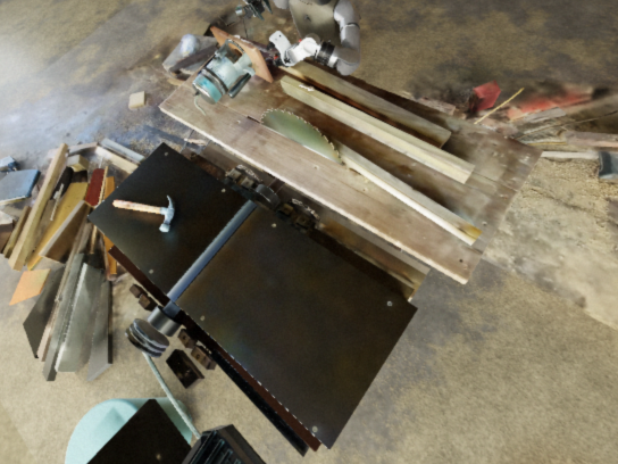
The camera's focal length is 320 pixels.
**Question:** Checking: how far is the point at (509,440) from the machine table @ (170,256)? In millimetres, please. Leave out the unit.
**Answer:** 1563

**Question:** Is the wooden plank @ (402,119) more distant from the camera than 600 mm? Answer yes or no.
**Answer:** yes

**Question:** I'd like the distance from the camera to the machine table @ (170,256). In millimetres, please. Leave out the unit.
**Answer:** 1033

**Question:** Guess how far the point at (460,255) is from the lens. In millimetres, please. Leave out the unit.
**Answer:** 911

